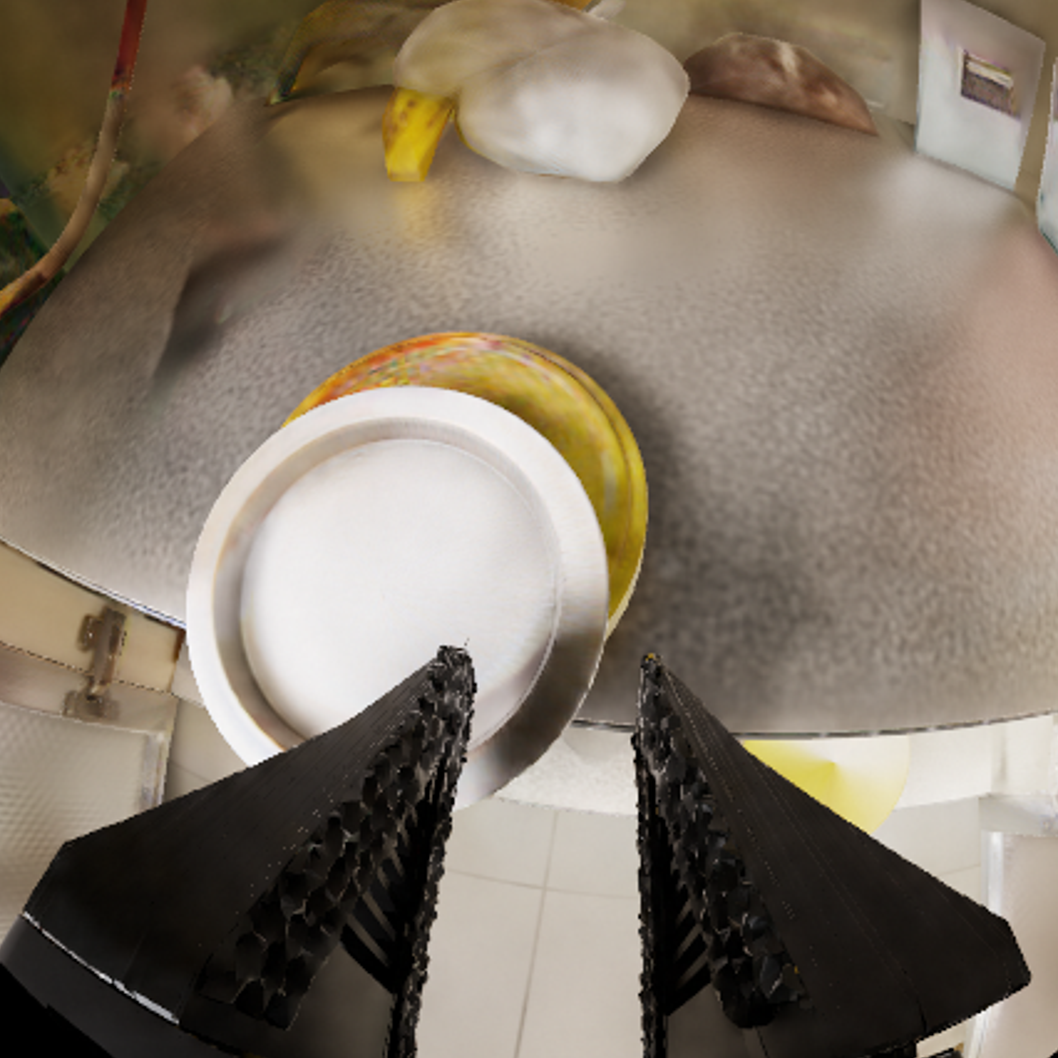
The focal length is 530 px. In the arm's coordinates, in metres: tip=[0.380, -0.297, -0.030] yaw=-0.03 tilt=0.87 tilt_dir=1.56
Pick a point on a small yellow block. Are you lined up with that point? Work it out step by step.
Small yellow block: at (411, 160)
Spot straight below the gripper: (556, 683)
Error right in the image ≈ -0.097 m
Error up in the image ≈ 0.247 m
Image right, in the arm's axes = (cos(yaw), sin(yaw)) = (cos(-0.03), sin(-0.03)) = (1.000, -0.030)
Image up, in the arm's axes = (-sin(yaw), cos(yaw)) = (0.030, 1.000)
Move = error right × image right + error up × image up = -0.097 × (1.000, -0.030) + 0.247 × (0.030, 1.000) = (-0.090, 0.250) m
Target = tip + move = (0.380, -0.297) + (-0.090, 0.250) = (0.290, -0.047) m
Length of the move = √((-0.090)² + 0.250²) = 0.266 m
Lined up (within 0.02 m)? 0.266 ≥ 0.02, so no
